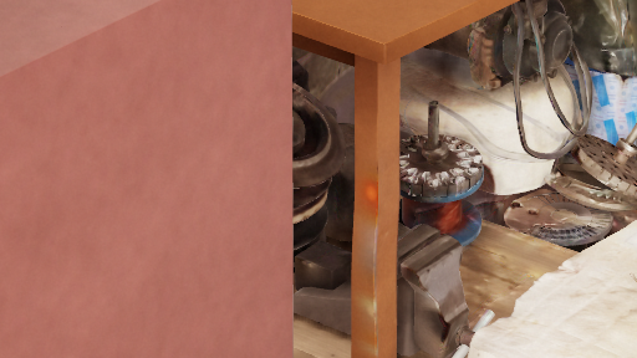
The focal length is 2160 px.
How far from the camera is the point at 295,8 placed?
2751 millimetres

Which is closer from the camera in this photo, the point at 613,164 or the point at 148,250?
the point at 148,250

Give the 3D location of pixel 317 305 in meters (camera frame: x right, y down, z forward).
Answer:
(-0.001, 0.182, 3.114)

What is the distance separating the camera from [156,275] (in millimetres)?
1817

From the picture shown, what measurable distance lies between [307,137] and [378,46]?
1.808 feet

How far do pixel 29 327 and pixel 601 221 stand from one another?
1831mm

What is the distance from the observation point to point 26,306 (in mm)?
1691

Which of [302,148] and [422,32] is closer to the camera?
[422,32]

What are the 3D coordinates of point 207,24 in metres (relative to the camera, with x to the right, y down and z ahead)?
(-0.091, -0.127, 1.769)

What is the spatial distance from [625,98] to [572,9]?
0.173m

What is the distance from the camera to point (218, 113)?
5.968 ft

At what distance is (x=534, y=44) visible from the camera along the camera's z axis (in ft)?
10.901

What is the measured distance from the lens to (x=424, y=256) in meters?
2.978

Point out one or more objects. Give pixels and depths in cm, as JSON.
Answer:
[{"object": "stator", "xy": [441, 169], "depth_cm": 324.7}, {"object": "brownish disc", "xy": [525, 219], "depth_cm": 340.3}]

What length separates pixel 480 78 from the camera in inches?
132.69

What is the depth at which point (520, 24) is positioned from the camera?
126.10 inches

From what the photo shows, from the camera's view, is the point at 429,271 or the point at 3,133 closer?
the point at 3,133

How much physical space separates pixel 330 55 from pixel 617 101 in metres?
0.918
